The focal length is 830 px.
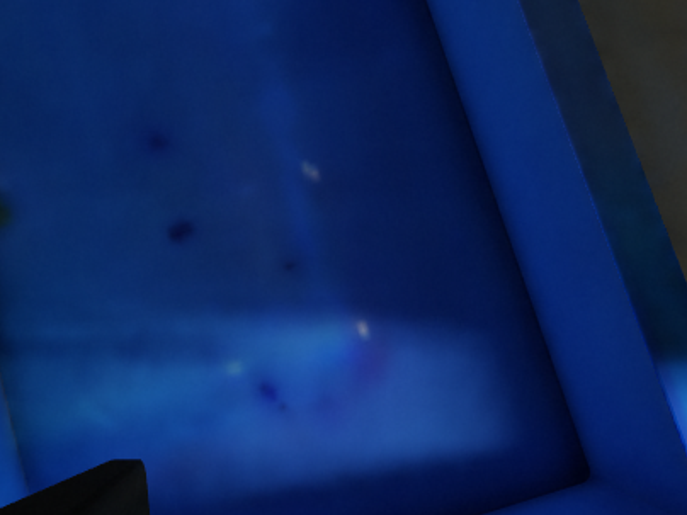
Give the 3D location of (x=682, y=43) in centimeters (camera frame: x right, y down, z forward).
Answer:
(7.8, -4.9, 19.2)

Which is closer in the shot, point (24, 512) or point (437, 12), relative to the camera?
point (24, 512)

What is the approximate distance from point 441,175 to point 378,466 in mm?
64

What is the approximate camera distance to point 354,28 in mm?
190

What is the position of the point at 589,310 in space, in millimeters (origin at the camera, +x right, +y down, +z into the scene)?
(42, 9, 140)

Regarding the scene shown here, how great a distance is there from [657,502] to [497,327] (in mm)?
52

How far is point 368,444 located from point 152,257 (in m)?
0.062

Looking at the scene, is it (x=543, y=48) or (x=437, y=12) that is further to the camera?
(x=437, y=12)

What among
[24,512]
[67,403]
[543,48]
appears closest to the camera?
[24,512]

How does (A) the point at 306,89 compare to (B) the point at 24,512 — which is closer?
(B) the point at 24,512

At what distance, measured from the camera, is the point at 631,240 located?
0.122 m

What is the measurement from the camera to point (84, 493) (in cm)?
5.6

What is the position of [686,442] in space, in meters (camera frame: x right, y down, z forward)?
(0.049, 0.026, 0.117)

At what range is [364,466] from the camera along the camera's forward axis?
17.3 cm

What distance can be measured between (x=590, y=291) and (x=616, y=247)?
1.6cm

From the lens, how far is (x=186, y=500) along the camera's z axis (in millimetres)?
173

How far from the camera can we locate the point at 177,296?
7.11 inches

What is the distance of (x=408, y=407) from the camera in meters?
0.175

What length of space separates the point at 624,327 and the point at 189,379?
9.3 centimetres

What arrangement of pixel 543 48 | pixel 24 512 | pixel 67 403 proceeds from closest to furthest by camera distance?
pixel 24 512 → pixel 543 48 → pixel 67 403

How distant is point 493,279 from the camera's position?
17.9cm

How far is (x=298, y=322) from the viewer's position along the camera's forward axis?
179 mm

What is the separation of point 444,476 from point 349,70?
92mm
